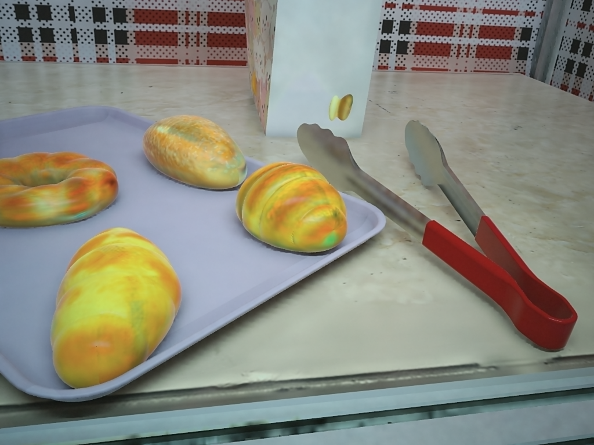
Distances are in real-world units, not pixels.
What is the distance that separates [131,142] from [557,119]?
0.544 meters

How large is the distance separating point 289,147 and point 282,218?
0.736ft

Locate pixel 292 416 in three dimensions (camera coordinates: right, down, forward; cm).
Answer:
(-0.2, 8.9, 25.8)

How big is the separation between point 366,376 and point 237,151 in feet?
0.777

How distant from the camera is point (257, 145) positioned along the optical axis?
573mm

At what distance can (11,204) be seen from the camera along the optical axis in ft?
1.225

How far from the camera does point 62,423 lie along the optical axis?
0.241 meters

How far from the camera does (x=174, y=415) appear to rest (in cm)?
25.2

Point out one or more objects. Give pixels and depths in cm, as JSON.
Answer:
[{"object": "orange ring shaped bread", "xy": [83, 179], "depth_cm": 40.5}, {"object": "oval bread", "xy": [200, 139], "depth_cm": 44.8}, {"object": "yellow bread", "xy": [114, 300], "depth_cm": 26.1}]

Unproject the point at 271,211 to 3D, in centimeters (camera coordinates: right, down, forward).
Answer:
(-1.6, -0.7, 36.5)

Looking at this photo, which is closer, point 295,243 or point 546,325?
point 546,325

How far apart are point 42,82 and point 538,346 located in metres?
0.675

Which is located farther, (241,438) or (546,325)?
(546,325)

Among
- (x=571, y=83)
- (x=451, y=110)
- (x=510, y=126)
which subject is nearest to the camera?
(x=510, y=126)

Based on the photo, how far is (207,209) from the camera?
425 mm

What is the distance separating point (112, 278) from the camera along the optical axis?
0.892ft

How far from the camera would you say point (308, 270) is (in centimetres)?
33.2

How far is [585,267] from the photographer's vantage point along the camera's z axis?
0.390 meters
